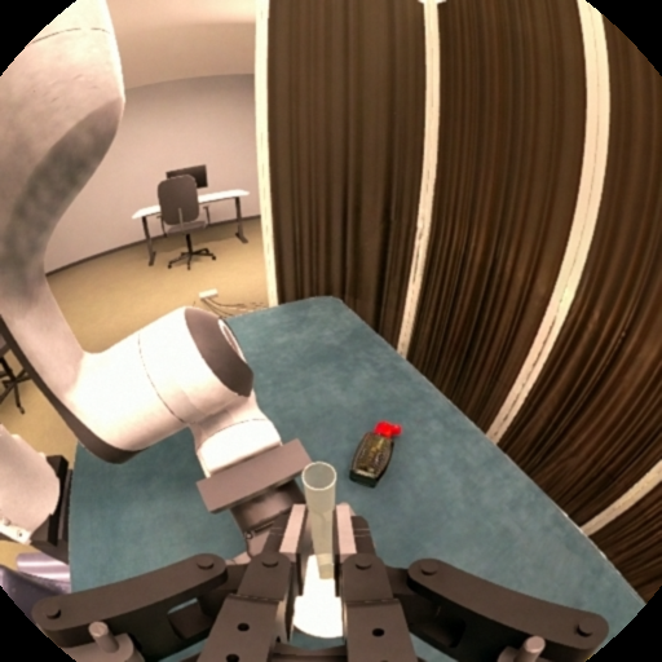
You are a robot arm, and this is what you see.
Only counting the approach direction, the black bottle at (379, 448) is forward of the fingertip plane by 289 mm.
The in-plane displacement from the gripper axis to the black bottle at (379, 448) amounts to 73 mm to the right and 55 mm down.
